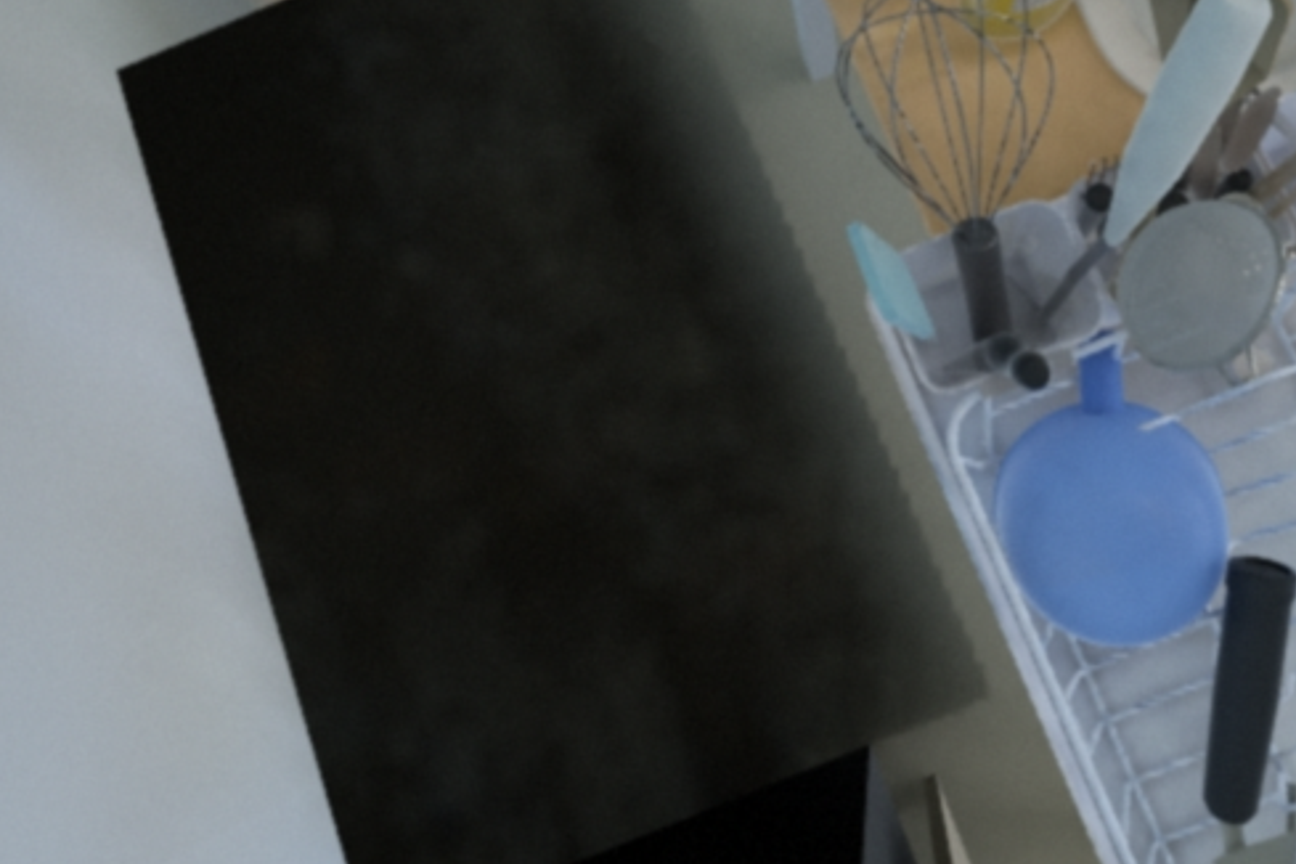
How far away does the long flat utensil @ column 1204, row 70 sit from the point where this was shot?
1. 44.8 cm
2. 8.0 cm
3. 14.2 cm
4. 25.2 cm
1

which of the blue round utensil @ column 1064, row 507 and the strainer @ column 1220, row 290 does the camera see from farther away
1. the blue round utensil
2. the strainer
1

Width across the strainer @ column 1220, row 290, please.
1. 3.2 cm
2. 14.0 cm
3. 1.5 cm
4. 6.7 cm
4

